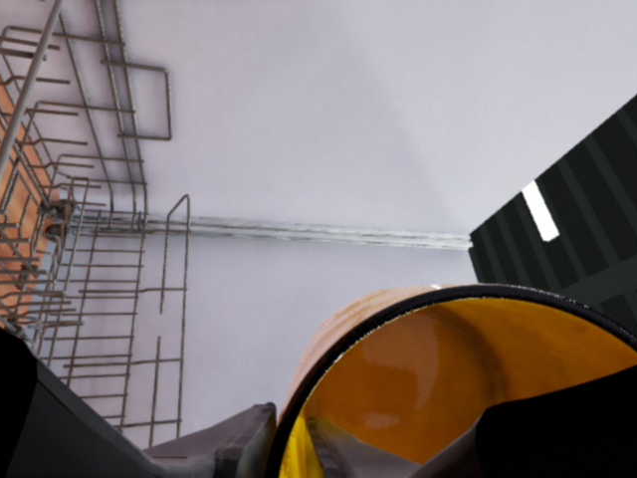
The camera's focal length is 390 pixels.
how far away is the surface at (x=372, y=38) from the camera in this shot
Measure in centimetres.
The camera is 50.5 centimeters from the surface at (x=372, y=38).
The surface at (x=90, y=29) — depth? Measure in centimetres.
44.9 centimeters from the camera.
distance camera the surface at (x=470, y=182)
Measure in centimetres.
About 81.1 centimeters from the camera.
